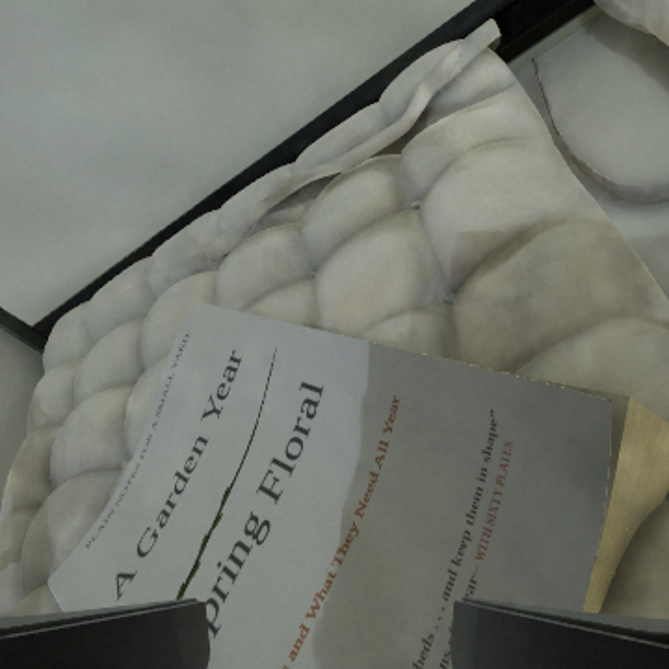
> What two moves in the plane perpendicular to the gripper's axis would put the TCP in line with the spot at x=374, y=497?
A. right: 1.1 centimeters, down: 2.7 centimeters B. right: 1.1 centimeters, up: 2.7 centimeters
A
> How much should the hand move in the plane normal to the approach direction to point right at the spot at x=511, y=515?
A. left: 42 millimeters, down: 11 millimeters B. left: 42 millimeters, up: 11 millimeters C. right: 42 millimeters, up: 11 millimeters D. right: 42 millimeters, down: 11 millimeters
D
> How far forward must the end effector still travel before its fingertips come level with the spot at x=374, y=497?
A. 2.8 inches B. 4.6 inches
A
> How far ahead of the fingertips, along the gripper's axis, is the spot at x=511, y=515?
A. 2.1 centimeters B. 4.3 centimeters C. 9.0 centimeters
B
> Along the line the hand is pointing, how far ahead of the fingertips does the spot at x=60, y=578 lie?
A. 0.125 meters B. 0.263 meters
A
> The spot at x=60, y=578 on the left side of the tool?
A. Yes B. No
A
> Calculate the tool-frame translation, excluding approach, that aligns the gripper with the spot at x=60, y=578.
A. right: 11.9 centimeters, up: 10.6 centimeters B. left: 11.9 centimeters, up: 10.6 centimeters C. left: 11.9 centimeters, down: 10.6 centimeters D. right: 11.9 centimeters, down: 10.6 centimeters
C
